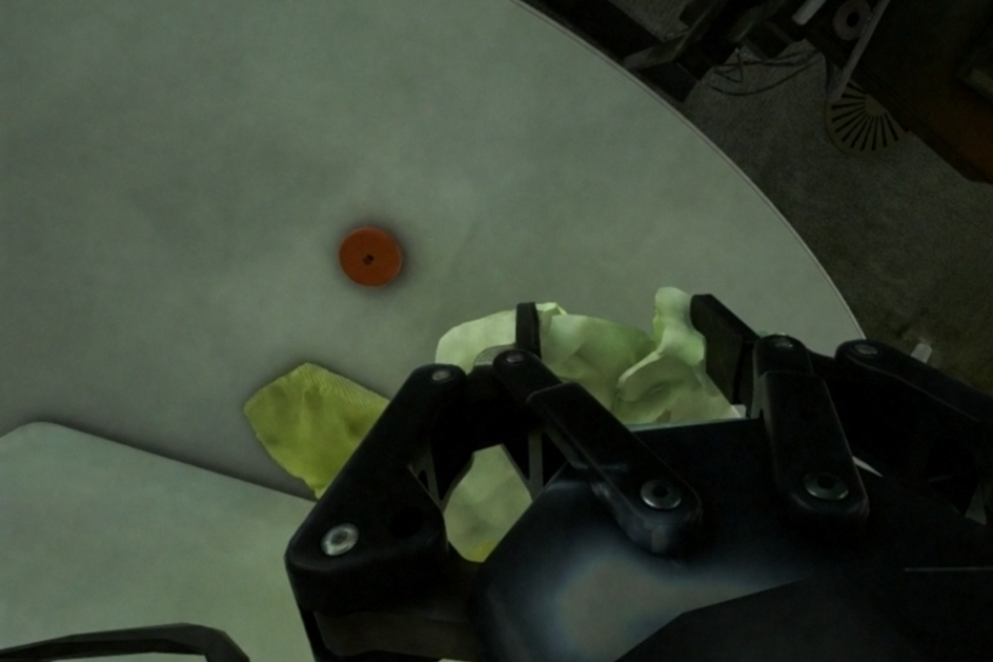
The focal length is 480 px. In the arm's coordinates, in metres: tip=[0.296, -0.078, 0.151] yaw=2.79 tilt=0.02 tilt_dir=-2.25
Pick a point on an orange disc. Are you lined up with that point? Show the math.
Orange disc: at (361, 263)
Spot straight below the gripper: (566, 225)
Gap right in the image ≈ -0.129 m
Gap up in the image ≈ -0.014 m
Image right, in the arm's axes = (cos(yaw), sin(yaw)) = (cos(2.79), sin(2.79)) = (-0.939, 0.344)
Image up, in the arm's axes = (-sin(yaw), cos(yaw)) = (-0.344, -0.939)
Move = gap right * image right + gap up * image up = -0.129 * (-0.939, 0.344) + (-0.014) * (-0.344, -0.939) = (0.126, -0.031) m
New position = tip + move = (0.296, -0.078) + (0.126, -0.031) = (0.422, -0.109) m
Distance to move = sqrt(0.126^2 + (-0.031)^2) = 0.130 m
Lined up (within 0.02 m)? 0.130 >= 0.02, so no
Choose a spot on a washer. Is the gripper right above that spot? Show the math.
Washer: at (847, 7)
Spot straight below the gripper: (566, 225)
Gap right in the image ≈ 0.147 m
Gap up in the image ≈ 0.113 m
Image right, in the arm's axes = (cos(yaw), sin(yaw)) = (cos(2.79), sin(2.79)) = (-0.939, 0.344)
Image up, in the arm's axes = (-sin(yaw), cos(yaw)) = (-0.344, -0.939)
Move = gap right * image right + gap up * image up = 0.147 * (-0.939, 0.344) + 0.113 * (-0.344, -0.939) = (-0.177, -0.056) m
New position = tip + move = (0.296, -0.078) + (-0.177, -0.056) = (0.119, -0.134) m
Distance to move = sqrt((-0.177)^2 + (-0.056)^2) = 0.186 m
Lined up (within 0.02 m)? 0.186 >= 0.02, so no
